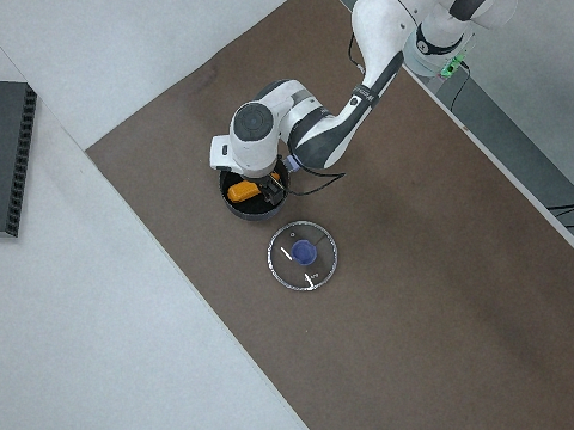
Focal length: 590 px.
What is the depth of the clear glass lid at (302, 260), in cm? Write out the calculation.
True size ≈ 17.1 cm
Opposite edges: (302, 221), (302, 290)
Apparent size = 290 - 221 = 69 px
Distance from the camera = focal length · true size / apparent size = 590 · 17.1 / 69 = 146.2 cm
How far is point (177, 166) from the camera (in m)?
1.51
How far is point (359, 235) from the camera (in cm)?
148.8
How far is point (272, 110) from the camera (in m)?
1.02
